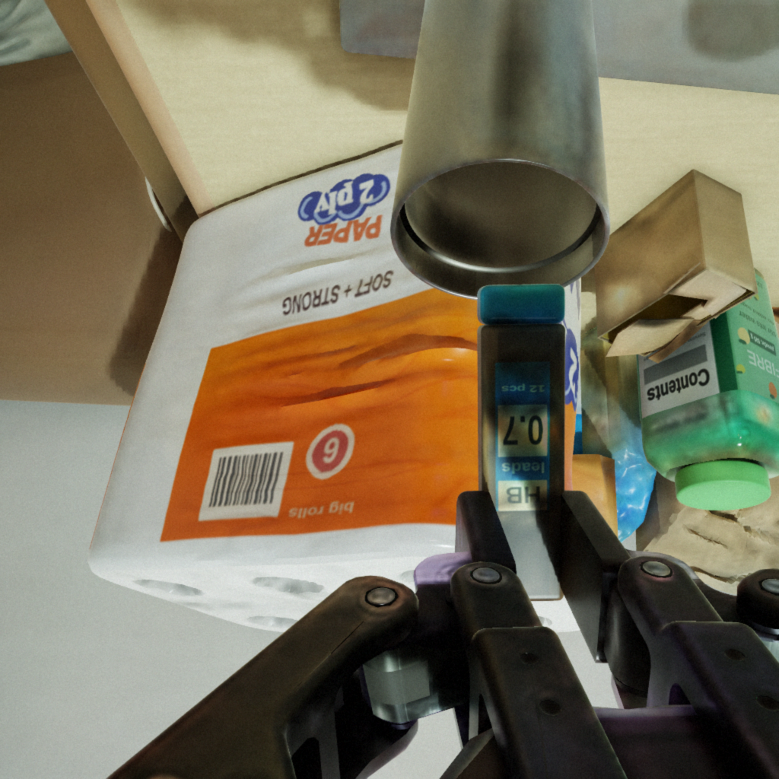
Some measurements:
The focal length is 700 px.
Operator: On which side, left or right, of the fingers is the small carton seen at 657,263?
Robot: Right
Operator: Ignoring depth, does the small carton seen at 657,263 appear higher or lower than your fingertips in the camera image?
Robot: Higher
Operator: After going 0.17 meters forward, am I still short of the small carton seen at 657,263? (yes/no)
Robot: Yes
